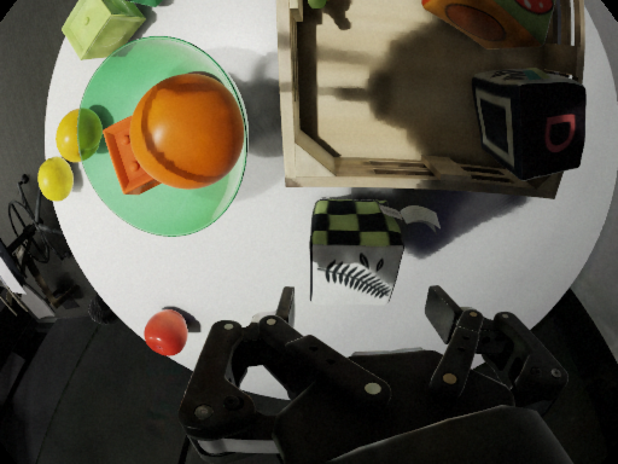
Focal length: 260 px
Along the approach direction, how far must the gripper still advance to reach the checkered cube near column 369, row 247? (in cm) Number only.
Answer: 3.4
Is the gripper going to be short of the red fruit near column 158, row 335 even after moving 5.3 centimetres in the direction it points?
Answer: yes
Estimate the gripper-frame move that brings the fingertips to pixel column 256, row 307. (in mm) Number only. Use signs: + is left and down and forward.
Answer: 117, 119, 172
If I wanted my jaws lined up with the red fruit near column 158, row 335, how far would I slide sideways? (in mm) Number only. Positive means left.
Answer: 270
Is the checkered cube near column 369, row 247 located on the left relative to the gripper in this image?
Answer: no
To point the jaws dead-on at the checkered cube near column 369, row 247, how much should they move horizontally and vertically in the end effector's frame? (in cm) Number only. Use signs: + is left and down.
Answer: -1.2, -2.0
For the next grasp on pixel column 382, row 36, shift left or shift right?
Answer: right
